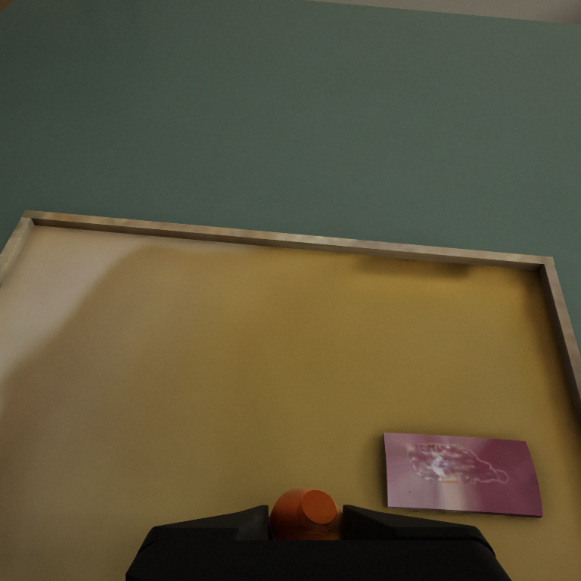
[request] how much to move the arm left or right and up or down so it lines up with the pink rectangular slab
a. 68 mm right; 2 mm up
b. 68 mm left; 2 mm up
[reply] a. 68 mm right; 2 mm up
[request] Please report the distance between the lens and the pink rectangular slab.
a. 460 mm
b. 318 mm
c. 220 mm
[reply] c. 220 mm
